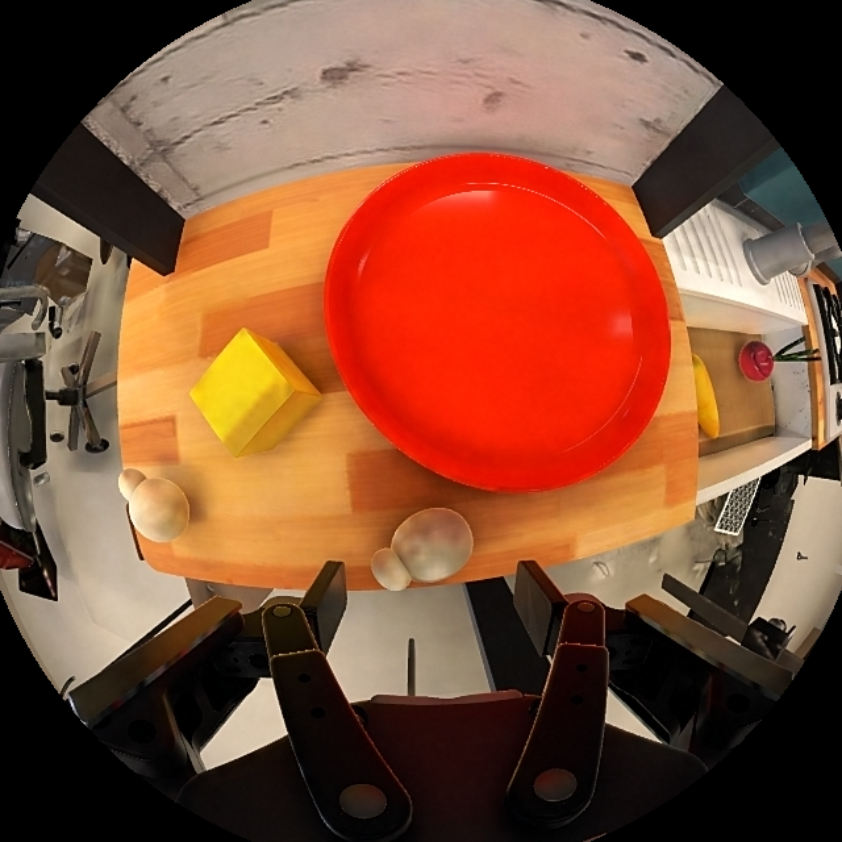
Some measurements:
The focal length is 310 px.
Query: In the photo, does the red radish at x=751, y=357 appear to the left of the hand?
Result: No.
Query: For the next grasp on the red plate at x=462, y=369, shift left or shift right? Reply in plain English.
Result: Relative to the end effector, the red plate at x=462, y=369 falls on the right.
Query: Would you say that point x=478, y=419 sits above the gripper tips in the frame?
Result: Yes.
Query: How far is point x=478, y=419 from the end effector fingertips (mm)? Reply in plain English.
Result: The straight-line distance between the gripper tips and point x=478, y=419 is 75 millimetres.
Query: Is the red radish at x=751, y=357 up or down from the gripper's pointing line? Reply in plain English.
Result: To aim directly at the red radish at x=751, y=357, the end effector must shift, in its own frame, up.
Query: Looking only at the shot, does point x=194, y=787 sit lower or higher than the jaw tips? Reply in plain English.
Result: In the shot, point x=194, y=787 appears lower than the jaw tips.
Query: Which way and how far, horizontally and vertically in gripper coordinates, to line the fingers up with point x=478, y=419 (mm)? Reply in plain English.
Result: Aligning the claw with point x=478, y=419 in gripper coordinates takes 23 millimetres to the right and 66 millimetres up.
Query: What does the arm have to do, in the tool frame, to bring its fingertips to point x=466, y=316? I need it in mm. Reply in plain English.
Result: The fingertips will meet point x=466, y=316 after a gripper-frame move of 19 millimetres to the right, 115 millimetres up and 27 millimetres forward.
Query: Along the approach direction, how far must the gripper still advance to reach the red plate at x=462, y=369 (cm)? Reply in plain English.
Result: Moving straight along its axis, the tool tip reaches the level of the red plate at x=462, y=369 after 2.7 centimetres.
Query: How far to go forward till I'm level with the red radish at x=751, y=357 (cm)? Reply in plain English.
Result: The approach depth from the fingertips to the red radish at x=751, y=357 is about 10.0 centimetres.
